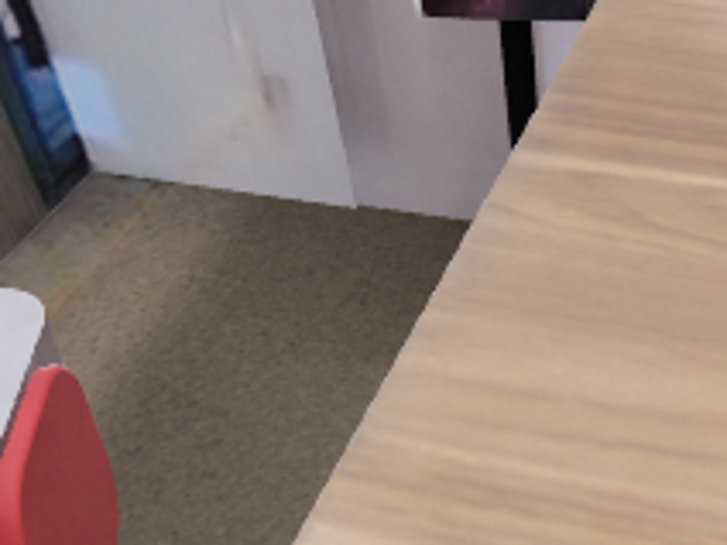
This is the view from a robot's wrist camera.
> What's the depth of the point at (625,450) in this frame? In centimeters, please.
30
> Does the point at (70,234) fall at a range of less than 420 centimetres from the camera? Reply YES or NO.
YES
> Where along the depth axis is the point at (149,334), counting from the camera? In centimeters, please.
173
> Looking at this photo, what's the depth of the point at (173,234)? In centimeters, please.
191
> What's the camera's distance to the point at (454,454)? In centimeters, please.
31
